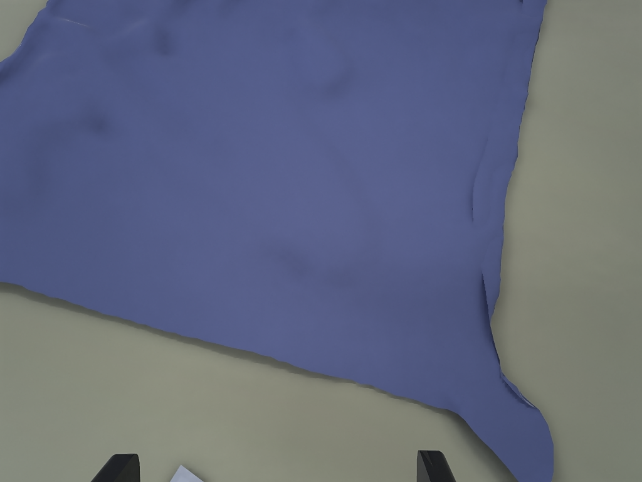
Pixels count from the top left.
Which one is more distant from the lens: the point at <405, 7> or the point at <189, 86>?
point at <405, 7>
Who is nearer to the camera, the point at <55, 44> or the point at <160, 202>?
point at <160, 202>
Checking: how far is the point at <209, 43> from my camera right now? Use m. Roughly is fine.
0.47
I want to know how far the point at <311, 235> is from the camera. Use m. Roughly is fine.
0.35
